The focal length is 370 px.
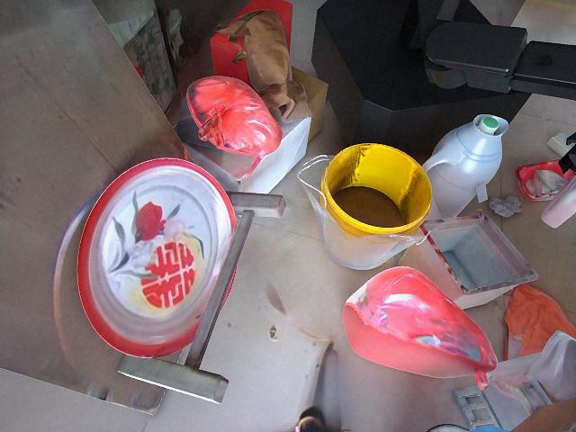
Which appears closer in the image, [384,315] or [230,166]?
[384,315]

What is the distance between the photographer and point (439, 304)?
75.7 centimetres

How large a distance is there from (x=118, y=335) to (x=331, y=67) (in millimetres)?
1074

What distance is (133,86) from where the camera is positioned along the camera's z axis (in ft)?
2.31

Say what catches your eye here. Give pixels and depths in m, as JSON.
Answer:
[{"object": "brown bag", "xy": [266, 34], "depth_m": 1.031}, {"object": "red plastic bag", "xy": [397, 300], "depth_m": 0.746}, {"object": "yellow bucket", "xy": [351, 195], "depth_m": 1.078}]

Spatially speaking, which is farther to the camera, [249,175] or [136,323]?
[249,175]

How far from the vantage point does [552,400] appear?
633 mm

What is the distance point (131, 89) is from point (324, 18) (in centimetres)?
86.9

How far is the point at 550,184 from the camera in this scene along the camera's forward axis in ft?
4.00

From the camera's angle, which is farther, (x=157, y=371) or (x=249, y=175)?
(x=249, y=175)

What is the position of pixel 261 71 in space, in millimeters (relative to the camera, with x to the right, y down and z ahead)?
(-74, -402, 1040)

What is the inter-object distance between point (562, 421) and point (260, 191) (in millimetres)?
841

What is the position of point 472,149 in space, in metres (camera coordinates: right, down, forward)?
(0.439, -0.157, 0.887)

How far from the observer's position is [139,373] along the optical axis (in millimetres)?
703

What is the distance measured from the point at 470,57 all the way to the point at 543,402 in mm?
630

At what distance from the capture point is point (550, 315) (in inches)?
38.15

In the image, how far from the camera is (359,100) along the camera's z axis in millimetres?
1133

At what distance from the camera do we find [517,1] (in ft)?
5.38
